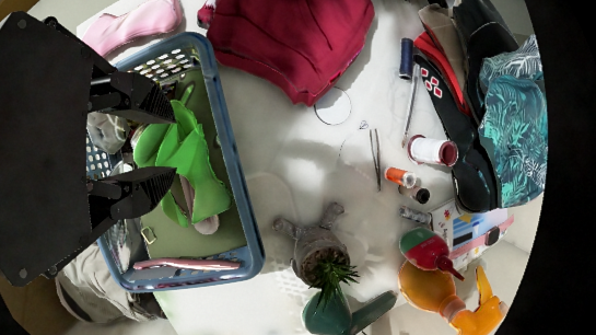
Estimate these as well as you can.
Along the gripper's own axes, the orange thread spool @ 400,180 is offset from the fingertips by 241 millimeters to the right, 39 millimeters down and 105 millimeters forward.
In end-effector coordinates, the vertical delta from the gripper's pointing axis to the folded dark red garment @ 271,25 is 149 millimeters up.
The thread spool @ 418,196 lies roughly 294 millimeters from the fingertips.
